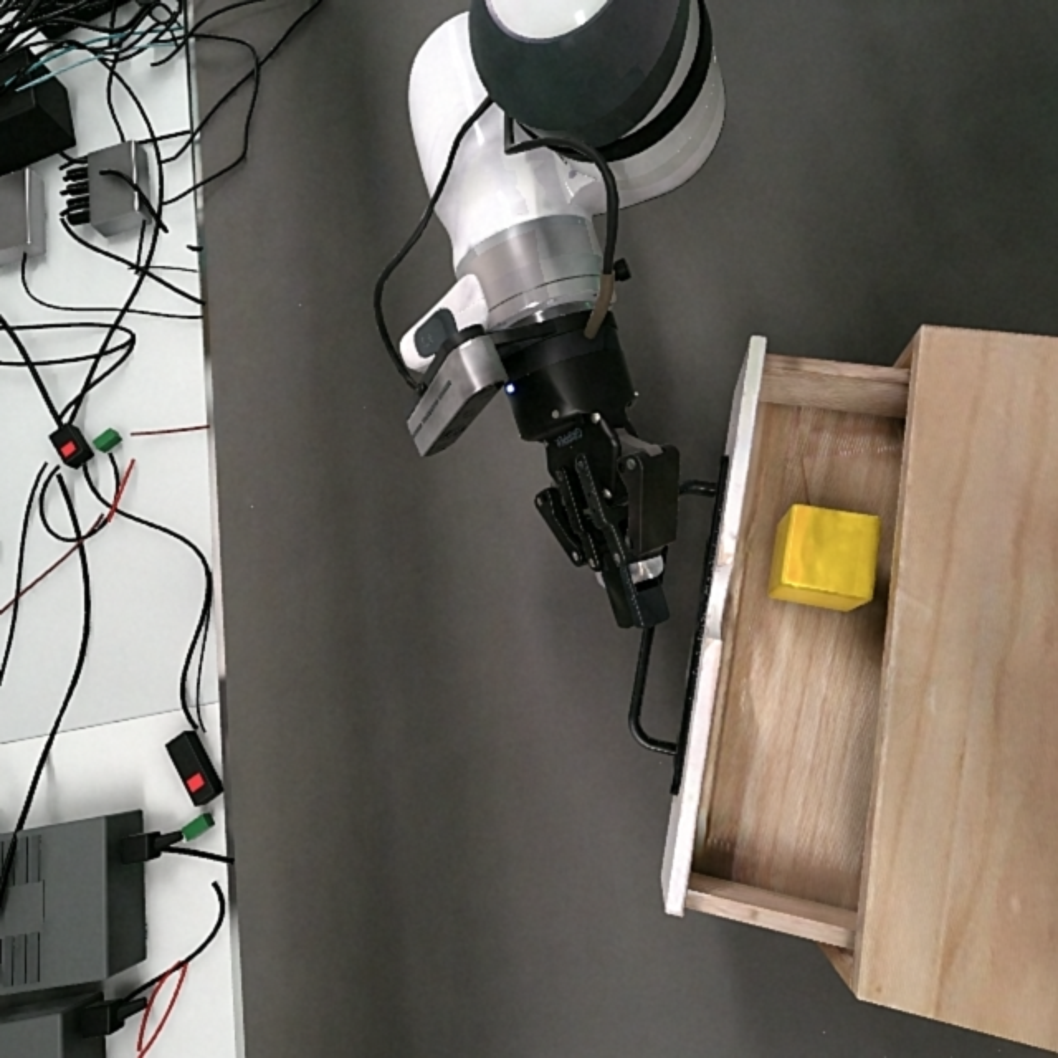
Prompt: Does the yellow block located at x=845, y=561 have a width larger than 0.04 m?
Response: Yes.

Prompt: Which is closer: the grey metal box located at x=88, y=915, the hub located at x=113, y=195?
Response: grey metal box

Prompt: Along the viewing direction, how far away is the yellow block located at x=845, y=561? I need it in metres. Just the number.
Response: 0.417

